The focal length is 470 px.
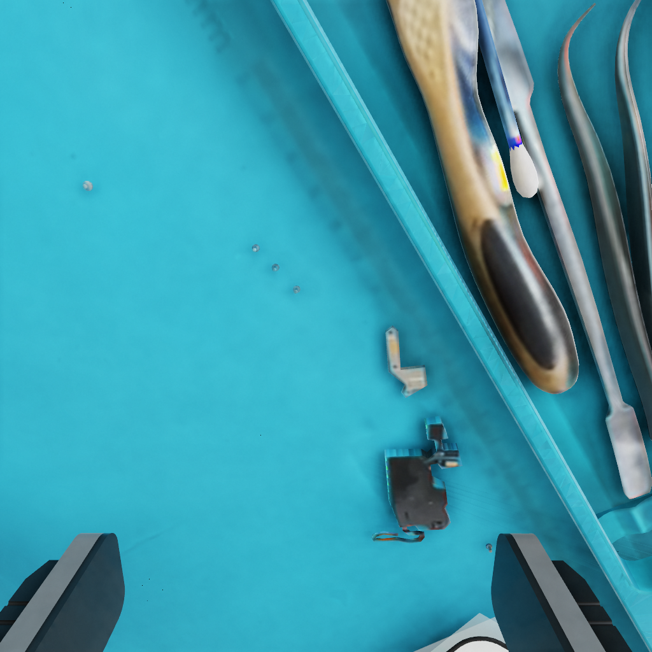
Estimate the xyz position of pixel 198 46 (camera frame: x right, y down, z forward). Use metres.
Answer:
(-0.029, -0.065, 0.109)

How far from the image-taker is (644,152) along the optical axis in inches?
4.09

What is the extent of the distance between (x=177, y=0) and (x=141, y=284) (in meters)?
0.070

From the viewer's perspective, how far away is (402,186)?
0.349ft

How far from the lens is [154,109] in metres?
0.115

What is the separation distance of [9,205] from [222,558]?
0.134 metres

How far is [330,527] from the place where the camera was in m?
0.161

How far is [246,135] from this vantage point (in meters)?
0.115

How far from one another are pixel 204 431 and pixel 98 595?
0.191ft

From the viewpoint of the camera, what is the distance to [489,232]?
0.107m

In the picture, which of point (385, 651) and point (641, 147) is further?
point (385, 651)

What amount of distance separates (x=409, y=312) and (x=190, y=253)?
6.2 centimetres

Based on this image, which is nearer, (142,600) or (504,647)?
(504,647)

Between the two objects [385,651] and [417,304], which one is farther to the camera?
[385,651]

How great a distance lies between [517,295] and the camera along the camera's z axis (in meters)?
0.112

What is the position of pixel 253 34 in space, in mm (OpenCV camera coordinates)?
(-17, -66, 107)

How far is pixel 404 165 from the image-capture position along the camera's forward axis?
11.5 centimetres
